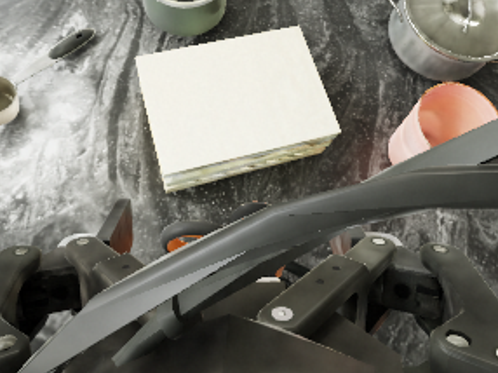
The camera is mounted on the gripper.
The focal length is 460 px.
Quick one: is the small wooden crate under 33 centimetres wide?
yes

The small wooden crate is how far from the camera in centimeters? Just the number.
40.4

